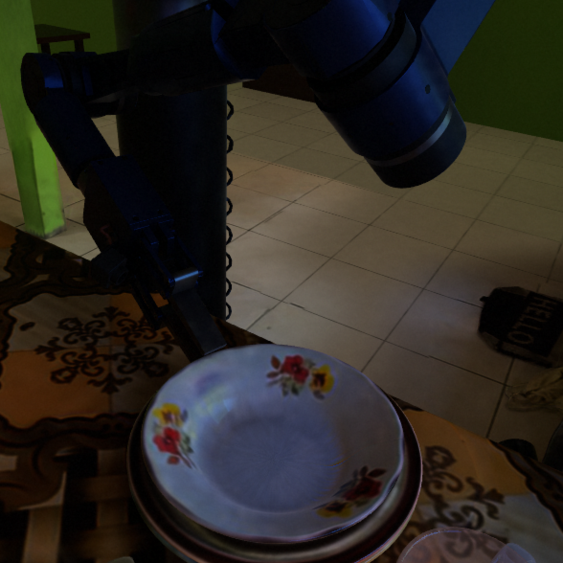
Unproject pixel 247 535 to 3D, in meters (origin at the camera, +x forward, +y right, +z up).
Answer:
(0.323, -0.020, -0.151)

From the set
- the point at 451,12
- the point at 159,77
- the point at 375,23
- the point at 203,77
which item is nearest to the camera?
the point at 375,23

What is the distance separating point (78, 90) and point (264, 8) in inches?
11.26

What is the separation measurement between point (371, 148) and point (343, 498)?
23.7 cm

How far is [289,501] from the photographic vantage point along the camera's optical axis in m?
0.391

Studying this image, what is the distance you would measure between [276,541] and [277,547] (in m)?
0.027

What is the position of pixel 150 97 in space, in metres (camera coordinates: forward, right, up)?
(0.719, -0.169, 0.239)

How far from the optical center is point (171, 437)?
1.302ft

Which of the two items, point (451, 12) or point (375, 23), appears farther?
point (451, 12)

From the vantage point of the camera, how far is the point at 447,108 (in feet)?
1.247

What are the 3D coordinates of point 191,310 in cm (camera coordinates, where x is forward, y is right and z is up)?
(45.5, -7.4, -2.4)

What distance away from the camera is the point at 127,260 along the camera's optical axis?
0.488 meters

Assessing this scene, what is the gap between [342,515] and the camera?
1.123 feet

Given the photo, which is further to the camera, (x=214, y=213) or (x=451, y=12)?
(x=214, y=213)

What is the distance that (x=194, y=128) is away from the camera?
751 millimetres

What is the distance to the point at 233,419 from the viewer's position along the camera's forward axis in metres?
0.450

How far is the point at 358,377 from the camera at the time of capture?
17.88 inches

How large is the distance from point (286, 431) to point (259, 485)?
2.29 inches

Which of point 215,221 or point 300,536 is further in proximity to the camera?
point 215,221

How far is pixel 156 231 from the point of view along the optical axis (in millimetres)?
475

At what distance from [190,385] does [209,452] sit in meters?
0.055

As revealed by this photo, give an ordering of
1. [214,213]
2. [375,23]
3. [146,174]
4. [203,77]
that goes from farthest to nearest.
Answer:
[214,213] → [146,174] → [203,77] → [375,23]

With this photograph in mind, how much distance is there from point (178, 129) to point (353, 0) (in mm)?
473
